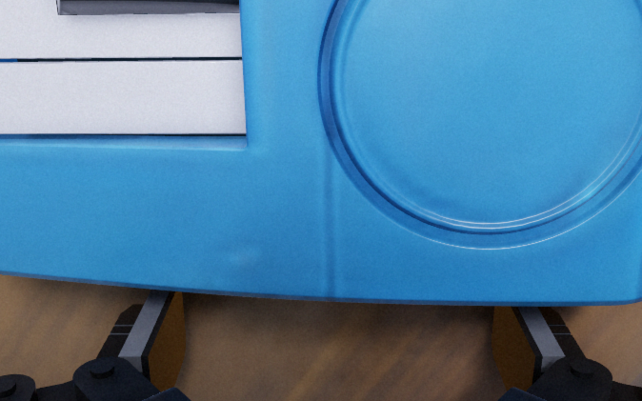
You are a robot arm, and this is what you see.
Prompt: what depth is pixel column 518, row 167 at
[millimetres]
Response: approx. 136 mm

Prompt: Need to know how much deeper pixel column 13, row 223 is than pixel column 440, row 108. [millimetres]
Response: approx. 22 mm

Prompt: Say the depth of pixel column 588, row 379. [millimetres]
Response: approx. 144 mm

